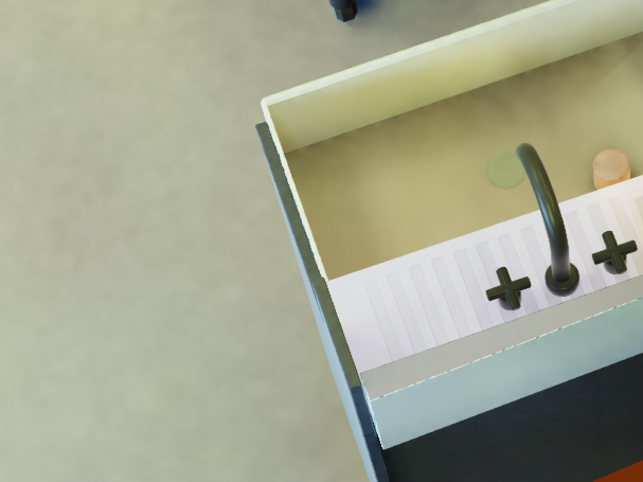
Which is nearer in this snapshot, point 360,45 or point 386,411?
point 386,411

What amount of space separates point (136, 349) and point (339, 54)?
0.366m

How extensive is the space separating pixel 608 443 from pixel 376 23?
0.686 m

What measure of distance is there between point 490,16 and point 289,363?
0.416m

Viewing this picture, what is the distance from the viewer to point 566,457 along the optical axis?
7.617 feet

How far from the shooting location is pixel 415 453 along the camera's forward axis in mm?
2205

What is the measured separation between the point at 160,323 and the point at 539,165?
773mm

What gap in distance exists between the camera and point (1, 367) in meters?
2.761

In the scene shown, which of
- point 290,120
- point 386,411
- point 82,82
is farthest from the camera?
point 82,82

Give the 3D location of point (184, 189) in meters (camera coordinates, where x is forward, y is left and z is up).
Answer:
(2.814, 0.135, 0.051)

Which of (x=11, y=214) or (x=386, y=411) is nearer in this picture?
(x=386, y=411)

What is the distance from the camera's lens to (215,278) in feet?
9.096

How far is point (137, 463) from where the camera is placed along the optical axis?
2.705m

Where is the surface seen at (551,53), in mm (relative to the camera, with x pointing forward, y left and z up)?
(2310, -186, 152)

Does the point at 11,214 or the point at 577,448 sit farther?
the point at 11,214

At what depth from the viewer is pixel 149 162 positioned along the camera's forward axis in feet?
9.286

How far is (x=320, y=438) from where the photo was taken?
8.838 ft

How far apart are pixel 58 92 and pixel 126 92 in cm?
7.0

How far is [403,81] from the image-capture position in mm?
2272

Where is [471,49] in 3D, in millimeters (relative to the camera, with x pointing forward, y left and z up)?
(2261, -119, 152)

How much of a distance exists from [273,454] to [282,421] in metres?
0.035

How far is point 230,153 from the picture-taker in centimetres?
282.5

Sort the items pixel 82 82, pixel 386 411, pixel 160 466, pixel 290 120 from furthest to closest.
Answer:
pixel 82 82, pixel 160 466, pixel 290 120, pixel 386 411
